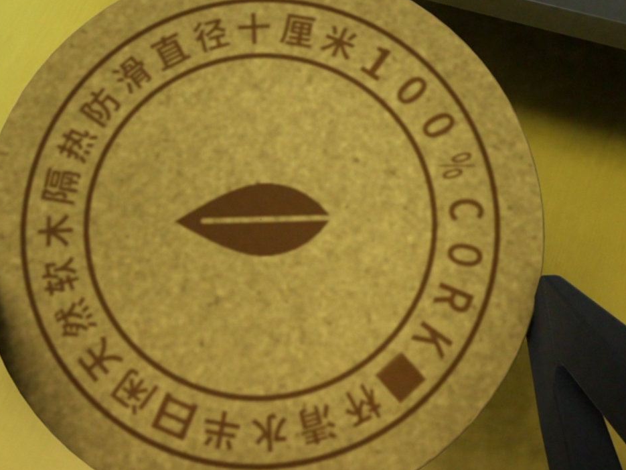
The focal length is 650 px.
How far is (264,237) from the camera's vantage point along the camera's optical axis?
113 millimetres

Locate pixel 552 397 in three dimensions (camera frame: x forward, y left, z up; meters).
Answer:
(0.102, -0.038, -0.026)

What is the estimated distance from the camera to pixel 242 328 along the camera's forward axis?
0.111 meters

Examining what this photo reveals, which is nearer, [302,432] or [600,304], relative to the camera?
[302,432]

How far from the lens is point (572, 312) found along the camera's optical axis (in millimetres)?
94

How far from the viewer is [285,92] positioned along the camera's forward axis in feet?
0.386

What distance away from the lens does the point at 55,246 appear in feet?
0.373

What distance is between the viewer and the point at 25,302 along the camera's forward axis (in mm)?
112

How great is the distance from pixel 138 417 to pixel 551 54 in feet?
1.171

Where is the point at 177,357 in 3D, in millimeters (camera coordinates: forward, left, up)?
(110, 23, -21)

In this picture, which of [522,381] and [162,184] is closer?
[162,184]

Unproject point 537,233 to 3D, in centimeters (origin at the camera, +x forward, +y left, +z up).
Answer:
(11.3, -3.9, 0.0)

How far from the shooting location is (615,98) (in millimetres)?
376

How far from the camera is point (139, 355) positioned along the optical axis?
4.35 inches

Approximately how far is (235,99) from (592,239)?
291 mm

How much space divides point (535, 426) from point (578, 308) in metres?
0.264

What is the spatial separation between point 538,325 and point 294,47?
0.065 m

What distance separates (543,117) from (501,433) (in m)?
0.180

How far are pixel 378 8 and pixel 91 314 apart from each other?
7.5cm

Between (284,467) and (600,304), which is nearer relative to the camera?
(284,467)

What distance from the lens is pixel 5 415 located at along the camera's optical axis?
0.373m
